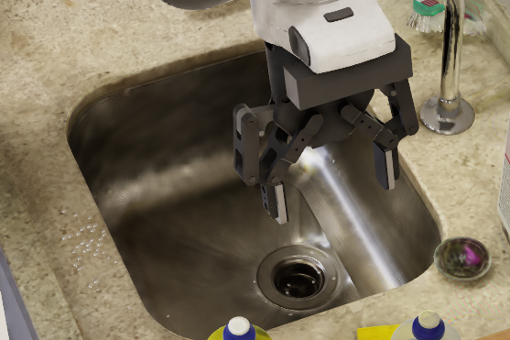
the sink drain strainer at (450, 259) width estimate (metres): 0.06
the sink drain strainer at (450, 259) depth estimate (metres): 1.86
